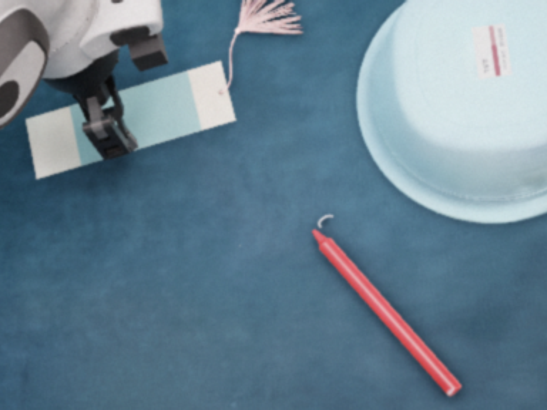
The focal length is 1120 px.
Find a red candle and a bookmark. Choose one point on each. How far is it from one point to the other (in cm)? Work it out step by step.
Red candle: pixel (379, 309), depth ≈ 99.3 cm
Bookmark: pixel (190, 94), depth ≈ 109.7 cm
Difference in the image plane ≈ 26.9 cm
Depth difference = 109.7 - 99.3 = 10.4 cm
Total distance = √(difference in the image plane² + depth difference²) = √(26.9² + 10.4²) = 28.8 cm
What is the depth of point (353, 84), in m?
1.074
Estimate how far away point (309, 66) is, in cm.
108.7
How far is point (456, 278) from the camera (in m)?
1.004
